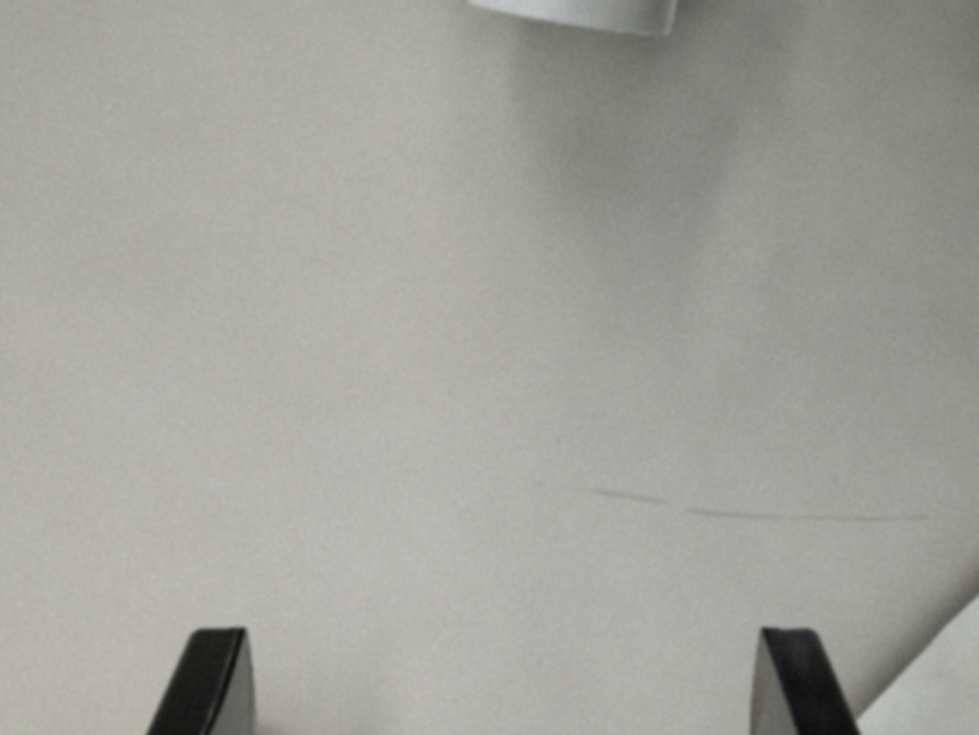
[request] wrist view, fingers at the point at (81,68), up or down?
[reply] Up
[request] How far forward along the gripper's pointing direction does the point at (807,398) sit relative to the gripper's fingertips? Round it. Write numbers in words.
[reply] Five inches
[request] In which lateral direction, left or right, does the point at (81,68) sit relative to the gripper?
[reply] Left
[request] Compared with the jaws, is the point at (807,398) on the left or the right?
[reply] Right
